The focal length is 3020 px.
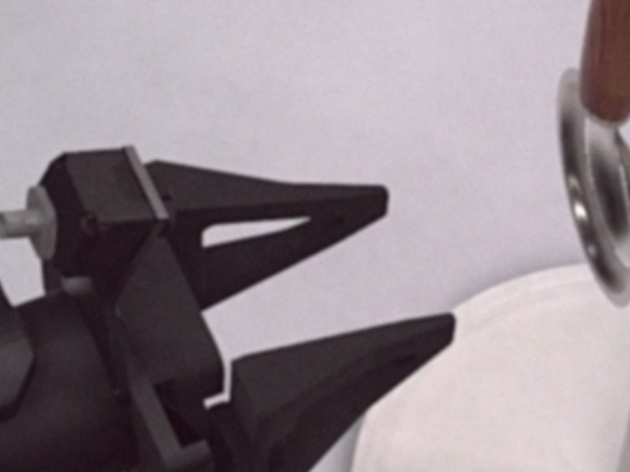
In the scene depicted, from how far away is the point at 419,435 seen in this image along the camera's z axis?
1126 millimetres

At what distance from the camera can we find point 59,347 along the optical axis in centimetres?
84.6

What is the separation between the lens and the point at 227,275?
35.89 inches

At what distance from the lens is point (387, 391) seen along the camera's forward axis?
889 millimetres

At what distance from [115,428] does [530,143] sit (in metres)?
0.400

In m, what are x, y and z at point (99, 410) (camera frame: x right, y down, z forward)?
(-0.060, 0.049, 0.845)

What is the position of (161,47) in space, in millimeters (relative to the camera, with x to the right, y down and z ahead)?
(-63, -77, 1231)

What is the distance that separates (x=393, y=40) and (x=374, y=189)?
0.342 metres

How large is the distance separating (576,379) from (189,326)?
32.6 centimetres

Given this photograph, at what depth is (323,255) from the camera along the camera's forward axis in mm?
1180

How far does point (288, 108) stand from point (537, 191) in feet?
0.349

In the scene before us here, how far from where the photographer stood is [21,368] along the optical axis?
0.835m

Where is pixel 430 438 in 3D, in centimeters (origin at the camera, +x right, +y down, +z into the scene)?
(4.3, 7.6, 112.5)

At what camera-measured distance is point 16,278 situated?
1.171 meters

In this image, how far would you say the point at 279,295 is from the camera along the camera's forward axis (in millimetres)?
1170

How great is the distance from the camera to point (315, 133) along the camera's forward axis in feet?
3.971
